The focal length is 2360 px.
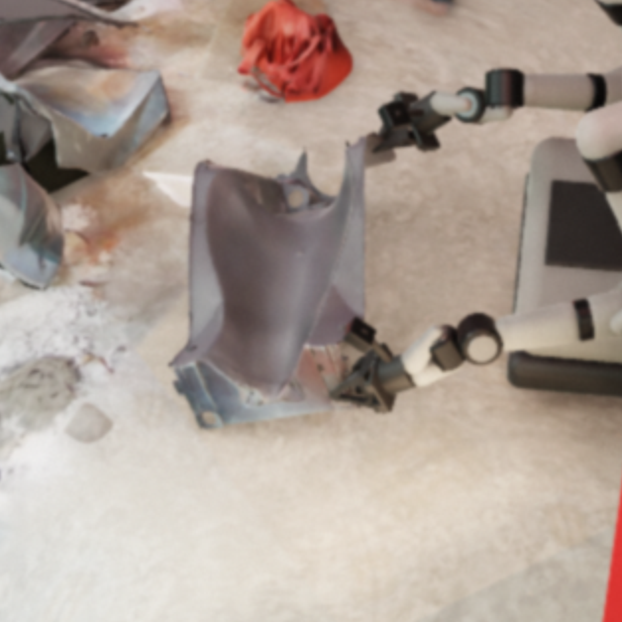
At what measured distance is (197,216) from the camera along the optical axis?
153.65 inches

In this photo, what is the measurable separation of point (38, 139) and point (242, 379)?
0.64 m

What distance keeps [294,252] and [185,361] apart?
1.029 ft

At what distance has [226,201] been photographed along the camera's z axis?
393.3 cm

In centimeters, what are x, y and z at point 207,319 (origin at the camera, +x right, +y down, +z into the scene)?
(-16.8, 1.5, 382.2)

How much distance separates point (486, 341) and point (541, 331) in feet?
0.28

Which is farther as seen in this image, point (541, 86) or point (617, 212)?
point (541, 86)

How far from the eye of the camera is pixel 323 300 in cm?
373.6

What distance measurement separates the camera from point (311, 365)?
364.9 centimetres

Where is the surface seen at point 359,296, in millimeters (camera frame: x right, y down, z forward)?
(77, -23, 3727)

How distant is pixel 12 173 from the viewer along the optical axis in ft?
13.16

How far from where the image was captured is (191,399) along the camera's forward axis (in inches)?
147.49

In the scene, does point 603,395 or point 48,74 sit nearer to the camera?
point 603,395

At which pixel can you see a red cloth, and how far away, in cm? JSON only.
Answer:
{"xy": [308, 52], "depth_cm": 430.7}

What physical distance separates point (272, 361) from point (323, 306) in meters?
0.13

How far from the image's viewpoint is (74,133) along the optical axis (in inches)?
160.89

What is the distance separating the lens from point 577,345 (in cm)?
369.0

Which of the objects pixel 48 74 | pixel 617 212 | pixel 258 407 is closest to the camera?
pixel 617 212

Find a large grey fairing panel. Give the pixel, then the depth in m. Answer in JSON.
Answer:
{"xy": [268, 248], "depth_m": 3.921}
